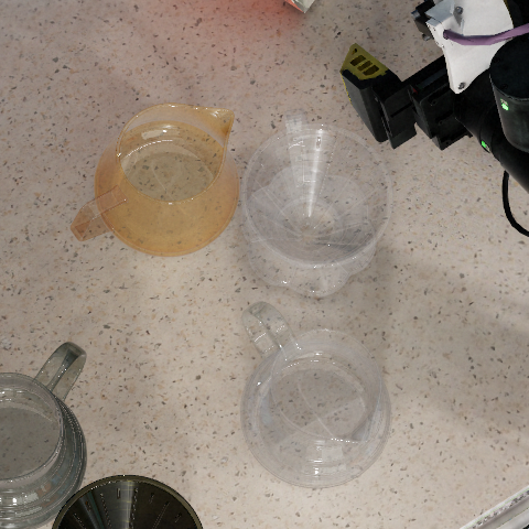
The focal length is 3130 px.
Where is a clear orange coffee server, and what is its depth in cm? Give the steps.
Position in the image: (137, 185)
Edges: (146, 254), (176, 103)
Span in the image = sqrt((176 - 146)^2 + (254 - 103)^2) = 154 px
True span: about 11.0 cm
Distance = focal length * true span / span in the image = 3130 * 11.0 / 154 = 223.6 cm
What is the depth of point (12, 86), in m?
2.277
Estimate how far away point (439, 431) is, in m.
2.200
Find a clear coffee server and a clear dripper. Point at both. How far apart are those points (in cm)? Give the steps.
Clear coffee server: at (293, 434), depth: about 212.9 cm
Clear dripper: at (346, 195), depth: about 220.9 cm
Difference in the image plane: about 17.0 cm
Depth difference = 220.9 - 212.9 = 8.0 cm
Distance = sqrt(difference in the image plane^2 + depth difference^2) = sqrt(17.0^2 + 8.0^2) = 18.8 cm
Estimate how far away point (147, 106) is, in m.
2.274
